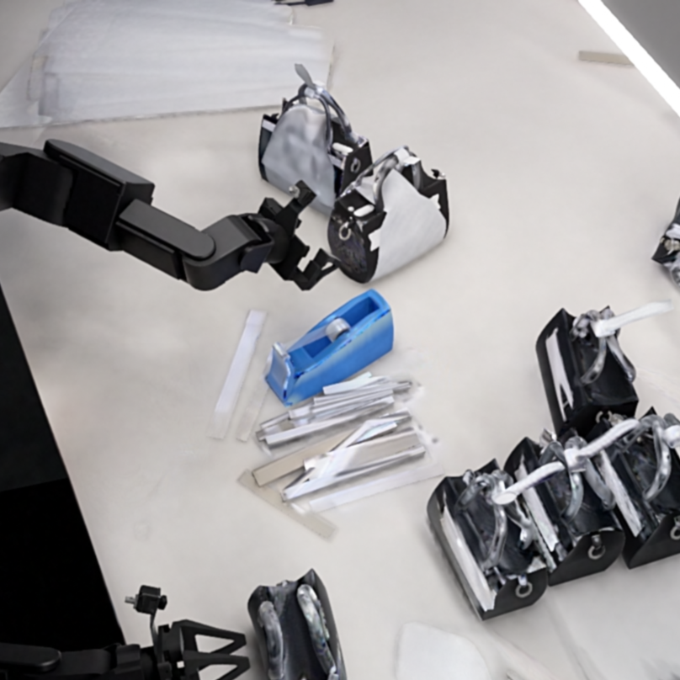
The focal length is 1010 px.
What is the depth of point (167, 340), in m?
1.703
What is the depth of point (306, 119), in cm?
174.2
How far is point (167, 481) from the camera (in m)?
1.564
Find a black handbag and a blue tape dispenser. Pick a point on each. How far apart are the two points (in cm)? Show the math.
Black handbag: at (579, 381), depth ≈ 148.5 cm
Blue tape dispenser: at (300, 370), depth ≈ 160.4 cm
Difference across the image ≈ 41.6 cm
Depth difference = 160.4 − 148.5 = 11.9 cm
Straight-line distance = √(difference across the image² + depth difference²) = √(41.6² + 11.9²) = 43.3 cm
